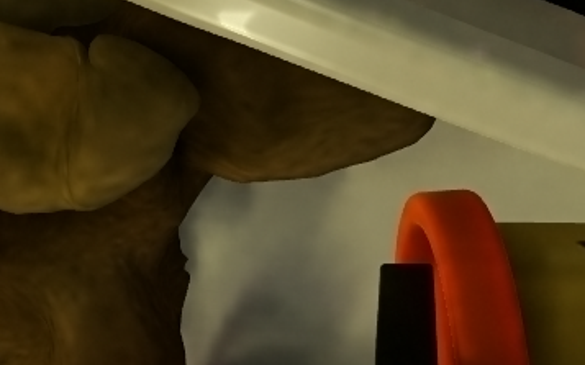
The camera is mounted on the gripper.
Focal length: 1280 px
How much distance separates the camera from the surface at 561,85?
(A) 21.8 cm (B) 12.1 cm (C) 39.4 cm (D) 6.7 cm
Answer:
(A) 21.8 cm
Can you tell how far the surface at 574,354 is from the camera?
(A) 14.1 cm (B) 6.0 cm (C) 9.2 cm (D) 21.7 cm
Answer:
(A) 14.1 cm
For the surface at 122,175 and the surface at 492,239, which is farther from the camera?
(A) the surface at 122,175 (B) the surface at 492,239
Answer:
(A) the surface at 122,175
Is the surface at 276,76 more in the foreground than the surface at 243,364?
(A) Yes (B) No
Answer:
(A) Yes
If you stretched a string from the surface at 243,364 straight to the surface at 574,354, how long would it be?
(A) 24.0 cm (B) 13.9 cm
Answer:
(A) 24.0 cm
